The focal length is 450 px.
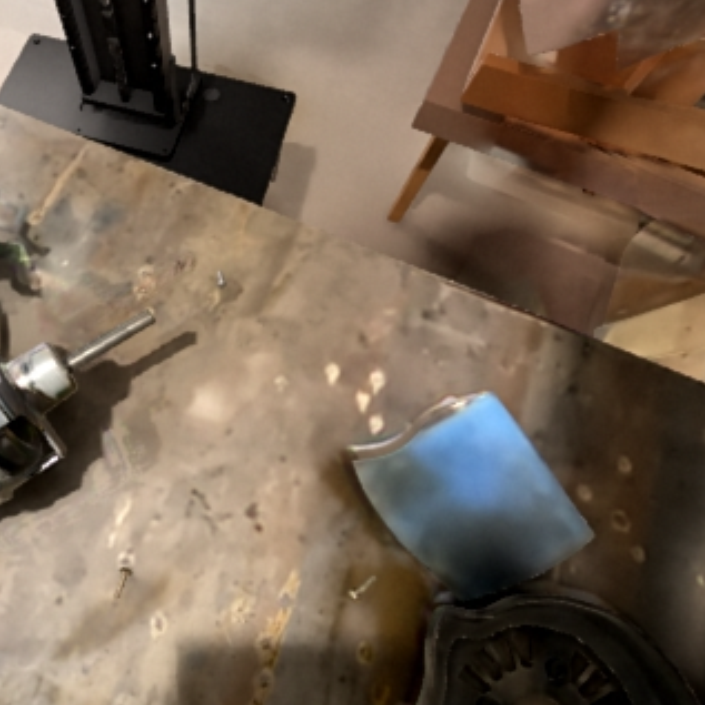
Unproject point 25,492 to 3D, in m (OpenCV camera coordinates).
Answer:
(-0.168, 0.074, 0.184)

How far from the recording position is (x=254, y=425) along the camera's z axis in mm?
236

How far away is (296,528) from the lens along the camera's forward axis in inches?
8.77

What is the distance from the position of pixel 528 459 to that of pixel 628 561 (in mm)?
74

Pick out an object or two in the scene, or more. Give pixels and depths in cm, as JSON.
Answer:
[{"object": "curved blue sheet", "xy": [445, 490], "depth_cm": 23.6}]

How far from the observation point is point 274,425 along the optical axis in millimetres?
239

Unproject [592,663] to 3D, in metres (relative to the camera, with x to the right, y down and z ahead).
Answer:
(0.103, 0.150, 0.242)

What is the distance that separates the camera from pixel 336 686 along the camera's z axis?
20.2 cm

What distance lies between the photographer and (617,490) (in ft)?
0.933

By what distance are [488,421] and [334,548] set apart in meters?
0.101

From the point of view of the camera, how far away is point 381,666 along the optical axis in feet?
0.695

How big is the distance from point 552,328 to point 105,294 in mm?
262

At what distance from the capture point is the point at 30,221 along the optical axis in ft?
0.785

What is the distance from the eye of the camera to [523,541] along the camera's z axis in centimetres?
23.7

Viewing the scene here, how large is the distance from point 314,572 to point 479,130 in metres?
0.738
